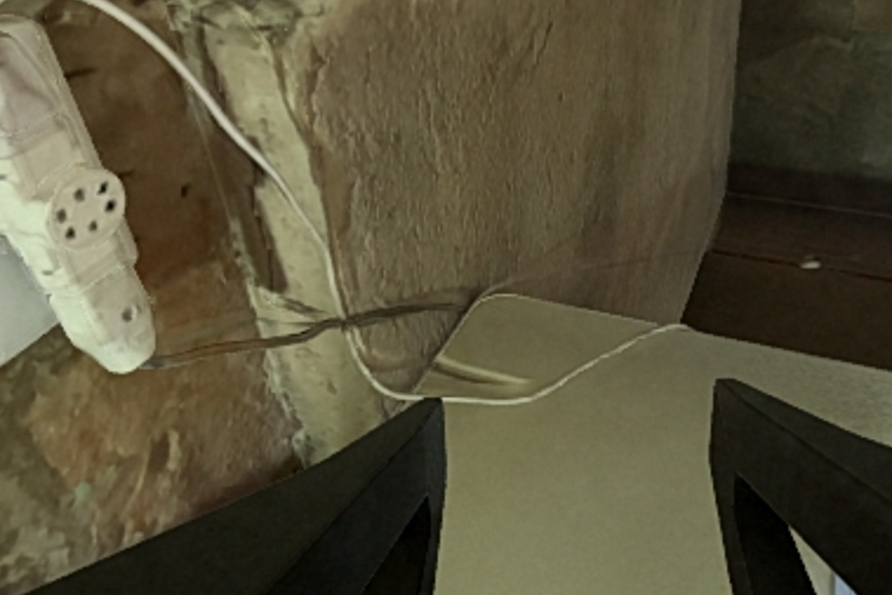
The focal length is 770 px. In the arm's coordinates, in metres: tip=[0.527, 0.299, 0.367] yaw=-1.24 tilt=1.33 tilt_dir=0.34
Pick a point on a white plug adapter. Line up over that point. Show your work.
White plug adapter: at (43, 146)
Going straight down, the gripper lands: below the picture
Error right in the picture ≈ -0.187 m
Error up in the picture ≈ 0.166 m
Picture right, in the arm's axes = (cos(yaw), sin(yaw)) = (cos(-1.24), sin(-1.24)) = (0.325, -0.946)
Picture up, in the arm's axes = (-sin(yaw), cos(yaw)) = (0.946, 0.325)
Move = error right × picture right + error up × picture up = -0.187 × (0.325, -0.946) + 0.166 × (0.946, 0.325) = (0.096, 0.231) m
Target = tip + move = (0.527, 0.299) + (0.096, 0.231) = (0.623, 0.530) m
Distance to move = √(0.096² + 0.231²) = 0.250 m
Lined up to begin with (within 0.02 m)? 0.250 ≥ 0.02, so no
